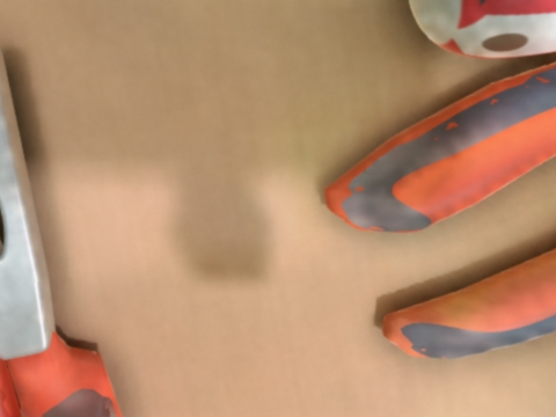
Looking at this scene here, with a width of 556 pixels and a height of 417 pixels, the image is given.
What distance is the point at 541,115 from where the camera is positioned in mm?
136

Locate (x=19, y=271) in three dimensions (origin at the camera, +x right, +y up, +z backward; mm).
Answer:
(-58, -14, -133)

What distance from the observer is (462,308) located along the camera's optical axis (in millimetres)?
145

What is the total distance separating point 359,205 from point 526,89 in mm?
45

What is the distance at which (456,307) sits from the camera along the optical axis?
0.478ft

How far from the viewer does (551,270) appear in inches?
5.76

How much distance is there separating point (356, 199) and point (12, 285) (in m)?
0.080

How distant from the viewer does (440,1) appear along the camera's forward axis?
114 millimetres

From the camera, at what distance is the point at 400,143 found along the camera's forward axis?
14.0 centimetres

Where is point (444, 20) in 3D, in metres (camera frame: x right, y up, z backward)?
(0.032, 0.036, -0.116)

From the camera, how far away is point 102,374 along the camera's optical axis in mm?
141

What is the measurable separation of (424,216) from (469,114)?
0.025 metres

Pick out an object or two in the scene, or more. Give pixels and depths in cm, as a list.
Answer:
- orange side cutters [439,176]: 13.7 cm
- orange long nose pliers [19,269]: 13.3 cm

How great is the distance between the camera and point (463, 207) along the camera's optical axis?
140 mm
